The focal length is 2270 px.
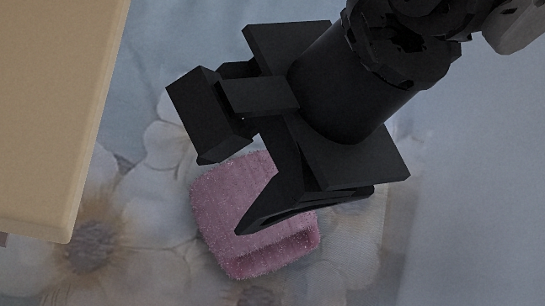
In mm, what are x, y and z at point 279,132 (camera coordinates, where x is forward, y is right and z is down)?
(1210, 4, -11)

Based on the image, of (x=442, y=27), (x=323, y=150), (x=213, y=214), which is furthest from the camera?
(x=213, y=214)

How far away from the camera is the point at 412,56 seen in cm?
117.4

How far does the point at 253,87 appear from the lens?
1166 millimetres

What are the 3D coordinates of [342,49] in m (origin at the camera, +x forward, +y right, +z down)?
(1.174, 0.036, -0.054)

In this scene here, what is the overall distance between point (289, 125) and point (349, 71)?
4.9 cm

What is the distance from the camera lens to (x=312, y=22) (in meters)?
1.251

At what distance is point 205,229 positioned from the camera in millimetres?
1355

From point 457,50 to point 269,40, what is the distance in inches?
4.01

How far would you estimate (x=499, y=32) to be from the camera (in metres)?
1.118

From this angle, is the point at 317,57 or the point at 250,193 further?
the point at 250,193

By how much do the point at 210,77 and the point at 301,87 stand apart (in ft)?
0.203

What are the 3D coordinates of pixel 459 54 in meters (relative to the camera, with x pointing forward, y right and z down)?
(1.198, 0.099, -0.052)

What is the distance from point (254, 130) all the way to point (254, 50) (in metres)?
0.079

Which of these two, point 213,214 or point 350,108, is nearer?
point 350,108

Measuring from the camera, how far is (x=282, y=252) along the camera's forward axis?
1360 millimetres

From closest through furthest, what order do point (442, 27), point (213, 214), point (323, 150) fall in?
1. point (442, 27)
2. point (323, 150)
3. point (213, 214)

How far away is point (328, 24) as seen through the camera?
1.258m

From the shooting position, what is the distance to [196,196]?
136.2cm

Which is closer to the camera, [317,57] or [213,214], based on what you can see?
[317,57]

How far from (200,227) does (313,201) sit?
16.1 cm

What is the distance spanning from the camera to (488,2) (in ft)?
3.650
